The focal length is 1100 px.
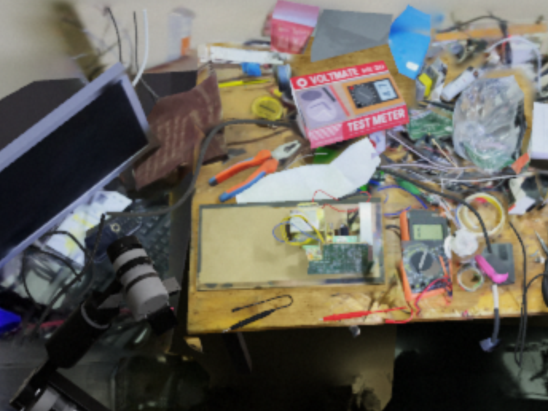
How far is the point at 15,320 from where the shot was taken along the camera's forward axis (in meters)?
2.230

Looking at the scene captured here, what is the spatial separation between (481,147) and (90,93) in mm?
750

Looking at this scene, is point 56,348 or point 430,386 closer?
point 56,348

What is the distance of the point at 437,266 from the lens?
2055 mm

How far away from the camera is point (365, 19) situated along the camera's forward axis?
7.273ft

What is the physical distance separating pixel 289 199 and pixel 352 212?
0.155 m

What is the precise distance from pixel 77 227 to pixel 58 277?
0.112 m

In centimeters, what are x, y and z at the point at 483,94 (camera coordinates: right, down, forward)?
(42.0, -22.2, 219.1)

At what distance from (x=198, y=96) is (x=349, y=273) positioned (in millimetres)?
510

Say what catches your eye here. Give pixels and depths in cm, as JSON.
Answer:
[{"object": "computer monitor", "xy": [101, 131], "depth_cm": 212.8}, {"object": "orange multimeter", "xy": [418, 227], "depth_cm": 209.5}, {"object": "beige rectangular board", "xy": [340, 236], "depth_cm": 199.1}, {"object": "grey panel", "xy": [341, 35], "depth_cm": 223.3}, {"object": "white sheet", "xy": [341, 182], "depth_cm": 217.9}]

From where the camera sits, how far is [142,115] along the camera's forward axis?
2192mm

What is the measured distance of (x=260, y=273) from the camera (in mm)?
2102

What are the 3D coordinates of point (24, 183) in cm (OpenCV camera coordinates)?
(-46.8, -4.1, 207.1)

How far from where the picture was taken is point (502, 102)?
2.172 m

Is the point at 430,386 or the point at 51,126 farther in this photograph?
the point at 430,386

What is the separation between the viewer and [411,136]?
2.193 m

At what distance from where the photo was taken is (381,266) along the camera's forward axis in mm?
2085

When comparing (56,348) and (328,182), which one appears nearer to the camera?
(56,348)
